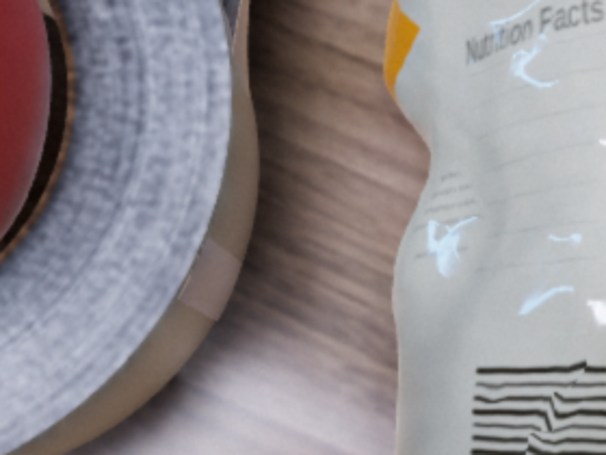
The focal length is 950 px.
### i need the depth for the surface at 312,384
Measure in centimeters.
~20.1 cm.

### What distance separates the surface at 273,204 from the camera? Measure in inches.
~8.2 in.

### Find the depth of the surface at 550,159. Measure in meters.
~0.140 m.

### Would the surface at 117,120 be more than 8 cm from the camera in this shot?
Yes.

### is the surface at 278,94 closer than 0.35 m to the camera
Yes.

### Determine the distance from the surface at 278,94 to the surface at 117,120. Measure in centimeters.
~5.8 cm.

